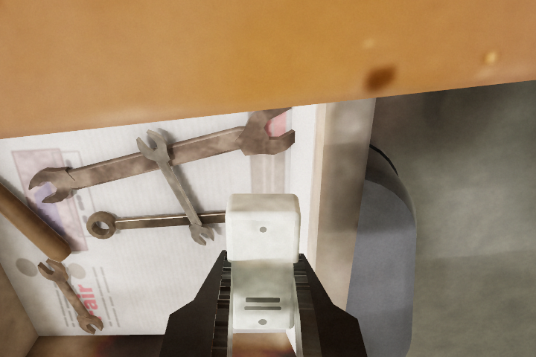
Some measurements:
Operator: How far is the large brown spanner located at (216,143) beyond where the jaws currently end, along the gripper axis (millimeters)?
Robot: 125 mm
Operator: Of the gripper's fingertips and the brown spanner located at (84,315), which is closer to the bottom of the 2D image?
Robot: The brown spanner located at (84,315)
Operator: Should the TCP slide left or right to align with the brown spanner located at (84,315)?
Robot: Left
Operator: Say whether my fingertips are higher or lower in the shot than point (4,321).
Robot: Higher
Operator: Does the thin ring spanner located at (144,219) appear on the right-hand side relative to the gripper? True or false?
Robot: False
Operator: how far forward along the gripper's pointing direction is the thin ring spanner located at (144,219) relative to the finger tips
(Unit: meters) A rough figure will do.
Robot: 0.13 m
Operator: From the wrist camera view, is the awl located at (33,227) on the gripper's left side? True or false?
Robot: True
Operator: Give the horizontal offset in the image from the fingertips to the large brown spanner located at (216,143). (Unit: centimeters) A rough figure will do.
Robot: 3 cm left
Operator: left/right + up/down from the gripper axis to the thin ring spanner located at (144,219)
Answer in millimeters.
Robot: 84 mm left / 74 mm down
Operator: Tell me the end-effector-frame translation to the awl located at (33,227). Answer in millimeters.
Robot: 160 mm left / 75 mm down / 119 mm forward
